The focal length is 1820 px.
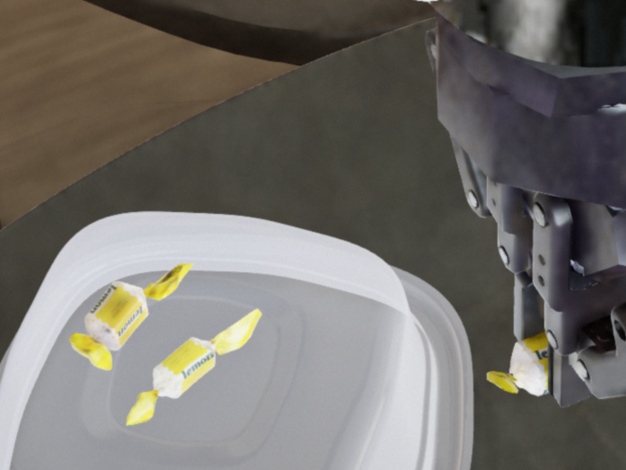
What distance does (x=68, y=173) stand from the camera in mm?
1707

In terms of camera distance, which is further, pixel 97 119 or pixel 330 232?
pixel 97 119

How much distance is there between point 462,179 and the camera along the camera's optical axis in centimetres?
53.5

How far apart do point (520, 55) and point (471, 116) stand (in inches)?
1.76

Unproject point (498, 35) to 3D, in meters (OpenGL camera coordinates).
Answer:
(0.039, 0.042, -0.384)

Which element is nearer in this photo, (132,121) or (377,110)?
(377,110)

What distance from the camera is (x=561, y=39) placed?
378mm

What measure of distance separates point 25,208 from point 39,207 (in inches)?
38.06

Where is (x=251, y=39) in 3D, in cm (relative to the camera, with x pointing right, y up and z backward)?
(-4.0, 12.6, -118.0)

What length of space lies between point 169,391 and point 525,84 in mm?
230

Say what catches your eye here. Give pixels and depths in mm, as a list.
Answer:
- sweet (525,368): 545 mm

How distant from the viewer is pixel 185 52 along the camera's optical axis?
1.783m

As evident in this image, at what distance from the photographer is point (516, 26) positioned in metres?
0.379

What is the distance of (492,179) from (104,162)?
1.300 meters

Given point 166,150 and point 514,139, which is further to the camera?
point 166,150

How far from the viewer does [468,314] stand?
68.4 centimetres

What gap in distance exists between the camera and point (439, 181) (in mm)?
722

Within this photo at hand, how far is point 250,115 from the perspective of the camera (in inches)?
29.55
